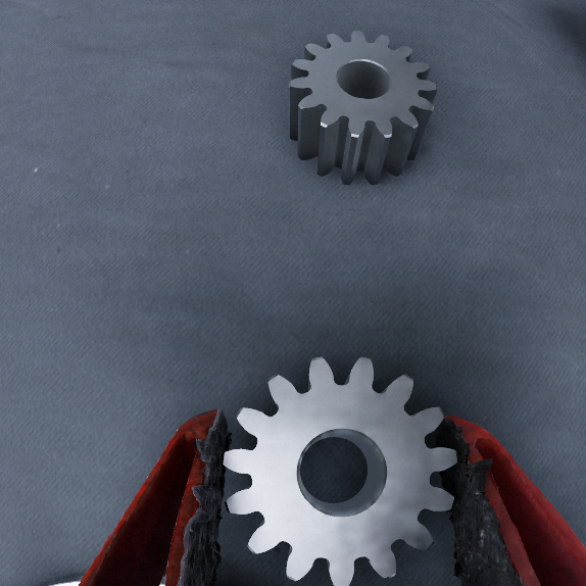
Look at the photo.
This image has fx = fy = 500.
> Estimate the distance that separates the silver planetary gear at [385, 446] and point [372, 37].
About 15.1 cm, straight-line.
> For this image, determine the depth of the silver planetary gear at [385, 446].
The camera is 8.3 cm from the silver planetary gear at [385, 446].
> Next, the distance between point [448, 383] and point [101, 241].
Somewhere around 10.8 cm.
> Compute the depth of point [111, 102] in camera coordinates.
The camera is 15.9 cm from point [111, 102].
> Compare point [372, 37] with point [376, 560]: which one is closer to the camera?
Point [376, 560].
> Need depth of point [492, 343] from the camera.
Close to 13.1 cm.
